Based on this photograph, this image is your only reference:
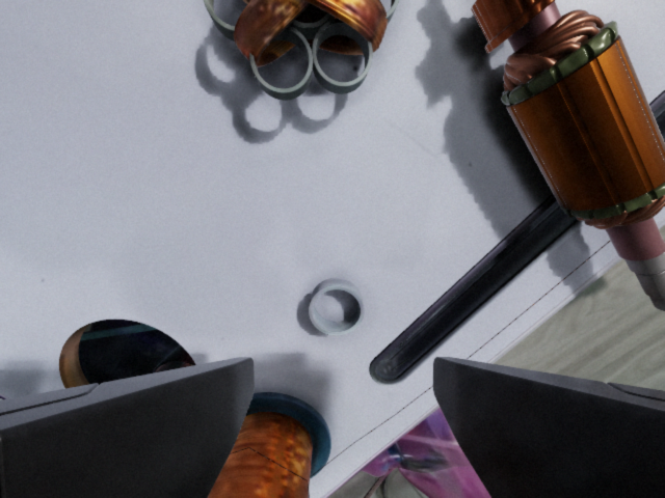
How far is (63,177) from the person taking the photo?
0.119 meters

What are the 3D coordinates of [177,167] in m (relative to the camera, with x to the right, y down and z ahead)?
(-0.070, -0.037, 0.117)

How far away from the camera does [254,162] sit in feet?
0.382

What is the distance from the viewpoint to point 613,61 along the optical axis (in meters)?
0.077

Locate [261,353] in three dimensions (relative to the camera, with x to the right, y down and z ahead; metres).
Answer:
(-0.040, 0.058, 0.144)

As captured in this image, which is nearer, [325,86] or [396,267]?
[325,86]

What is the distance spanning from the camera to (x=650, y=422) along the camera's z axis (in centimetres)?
2.6

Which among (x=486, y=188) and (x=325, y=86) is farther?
(x=486, y=188)

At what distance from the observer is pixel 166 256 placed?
129 mm

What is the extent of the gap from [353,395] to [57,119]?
198mm

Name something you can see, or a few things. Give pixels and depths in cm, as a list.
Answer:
- small grey ring (336, 327): 13.2 cm
- copper wound rotor (614, 169): 8.7 cm

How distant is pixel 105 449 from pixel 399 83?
0.432 ft

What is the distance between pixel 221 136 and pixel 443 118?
0.096 m

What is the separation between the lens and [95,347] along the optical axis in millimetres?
385

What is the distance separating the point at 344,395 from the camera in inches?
6.00

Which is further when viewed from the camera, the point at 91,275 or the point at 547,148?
the point at 91,275

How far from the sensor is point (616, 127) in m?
0.082

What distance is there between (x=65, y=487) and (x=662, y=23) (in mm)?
206
